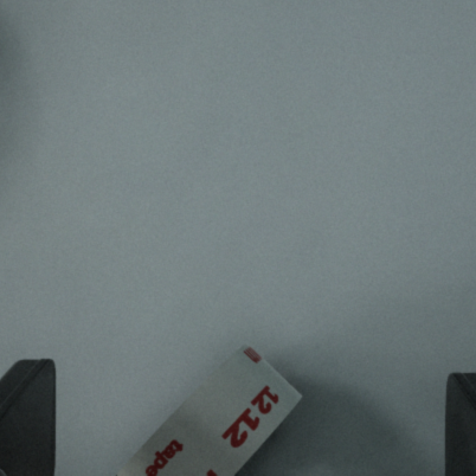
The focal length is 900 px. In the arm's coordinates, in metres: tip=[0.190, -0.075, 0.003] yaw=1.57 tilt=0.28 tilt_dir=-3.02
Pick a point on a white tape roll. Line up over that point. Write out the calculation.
White tape roll: pixel (224, 429)
Going straight down, the gripper lands at: (251, 415)
Gap right in the image ≈ -0.005 m
Gap up in the image ≈ -0.002 m
Image right, in the arm's axes = (cos(yaw), sin(yaw)) = (cos(1.57), sin(1.57)) = (0.001, 1.000)
Image up, in the arm's axes = (-sin(yaw), cos(yaw)) = (-1.000, 0.001)
Move = gap right × image right + gap up × image up = -0.005 × (0.001, 1.000) + (-0.002) × (-1.000, 0.001) = (0.002, -0.005) m
New position = tip + move = (0.190, -0.075) + (0.002, -0.005) = (0.192, -0.080) m
Distance to move = √(0.002² + (-0.005)²) = 0.005 m
Lined up before the move (within 0.02 m)? 0.005 < 0.02, so yes
